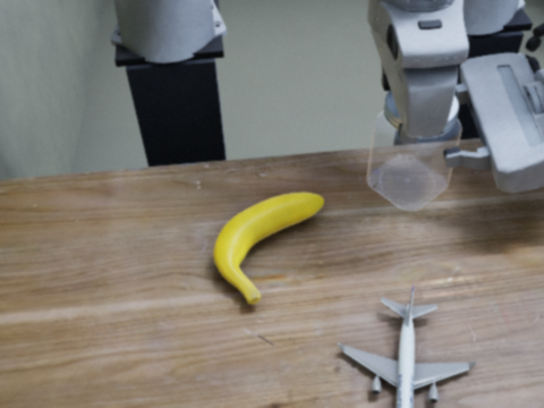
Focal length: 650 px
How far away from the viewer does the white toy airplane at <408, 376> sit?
62 cm.
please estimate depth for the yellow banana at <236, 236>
73 cm.
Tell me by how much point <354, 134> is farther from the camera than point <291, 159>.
132 cm.
